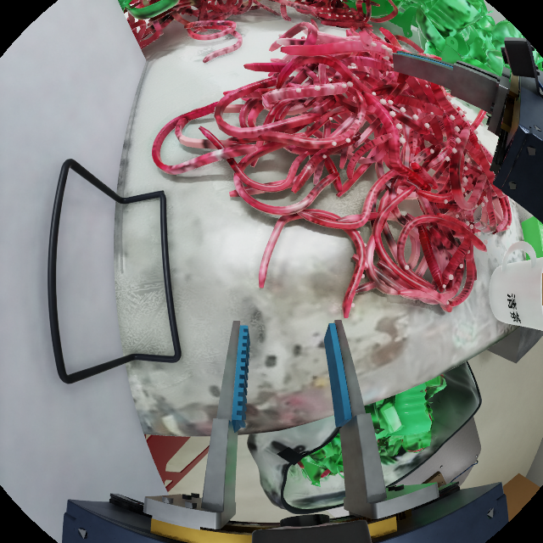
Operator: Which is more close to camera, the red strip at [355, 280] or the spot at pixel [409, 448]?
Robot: The red strip at [355, 280] is closest.
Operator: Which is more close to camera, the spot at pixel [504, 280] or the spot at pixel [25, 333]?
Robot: The spot at pixel [25, 333] is closest.
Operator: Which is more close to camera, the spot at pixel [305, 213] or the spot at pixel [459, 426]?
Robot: The spot at pixel [305, 213] is closest.
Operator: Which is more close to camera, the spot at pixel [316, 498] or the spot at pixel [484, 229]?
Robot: The spot at pixel [484, 229] is closest.
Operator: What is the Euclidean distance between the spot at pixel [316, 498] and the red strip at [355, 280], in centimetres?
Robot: Roughly 44.6 cm.
